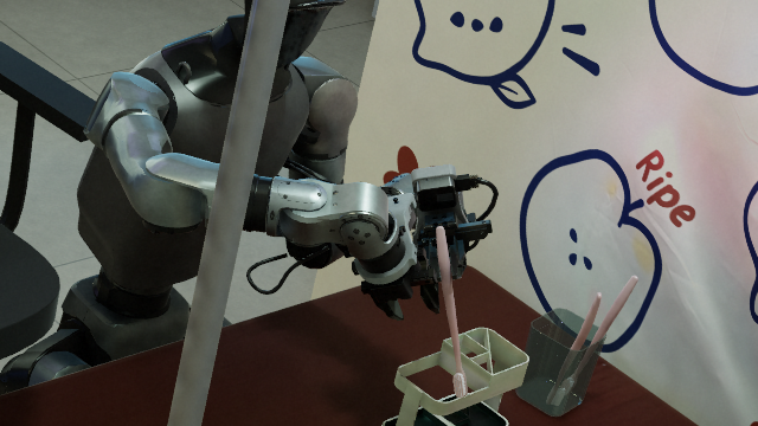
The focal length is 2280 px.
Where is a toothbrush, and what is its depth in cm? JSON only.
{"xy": [445, 271], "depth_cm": 244.4}
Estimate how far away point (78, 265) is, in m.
4.205
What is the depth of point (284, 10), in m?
1.357
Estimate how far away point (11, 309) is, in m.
3.149
